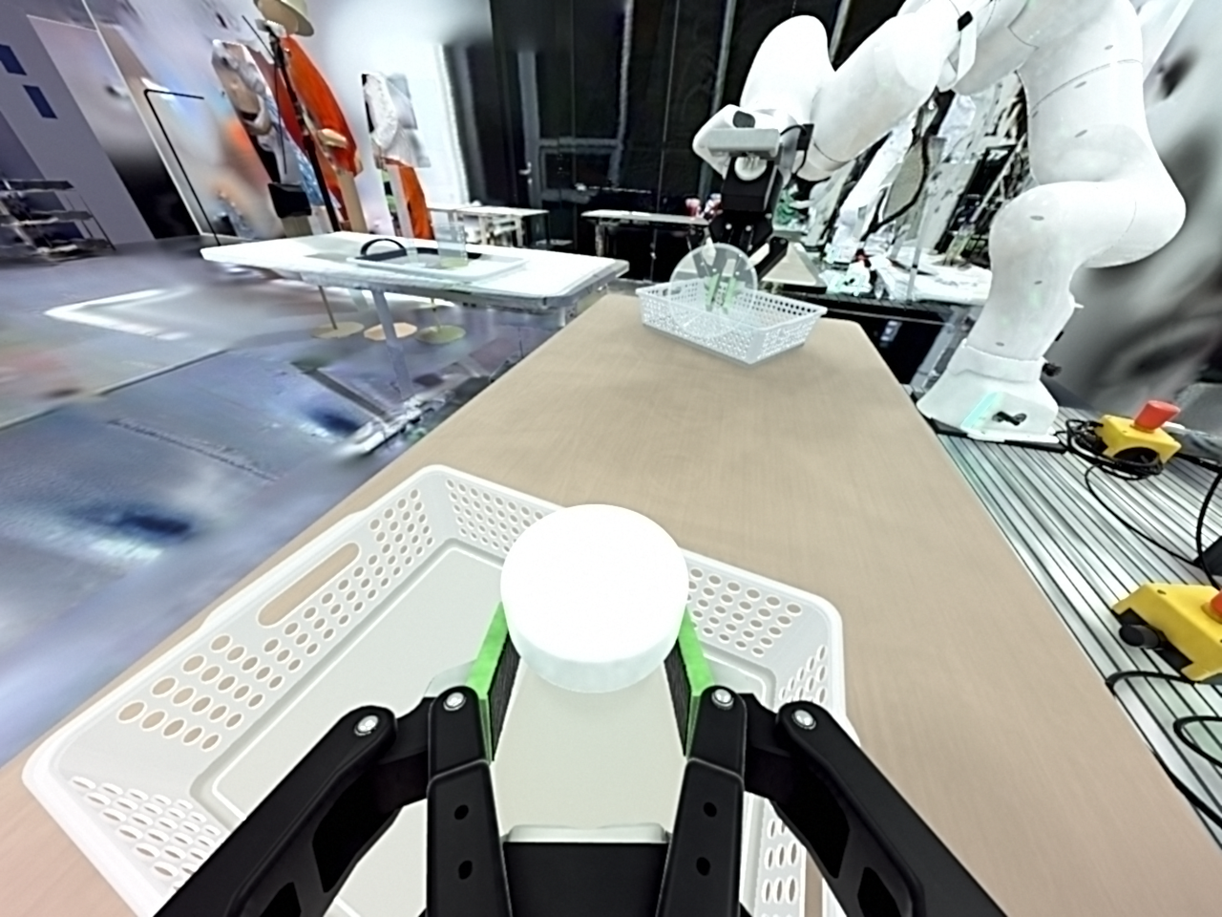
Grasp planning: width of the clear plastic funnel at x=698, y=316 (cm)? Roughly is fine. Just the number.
10
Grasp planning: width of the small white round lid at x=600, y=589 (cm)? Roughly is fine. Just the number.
5
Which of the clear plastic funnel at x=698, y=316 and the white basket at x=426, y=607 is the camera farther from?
clear plastic funnel
